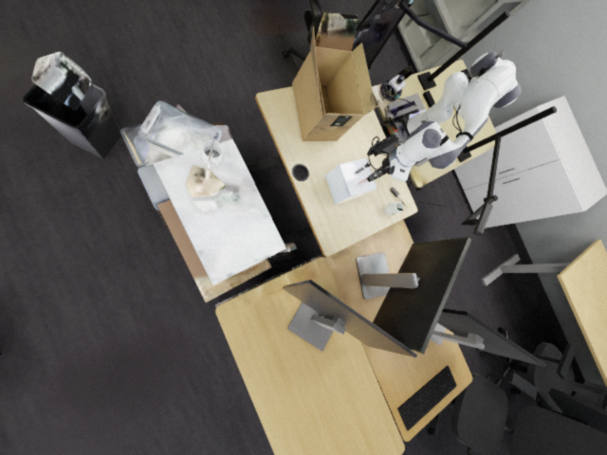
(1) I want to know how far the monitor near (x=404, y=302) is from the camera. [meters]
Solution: 1.18 m.
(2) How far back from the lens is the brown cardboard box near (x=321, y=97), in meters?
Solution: 1.23 m.
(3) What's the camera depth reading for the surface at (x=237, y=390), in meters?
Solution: 1.89 m.
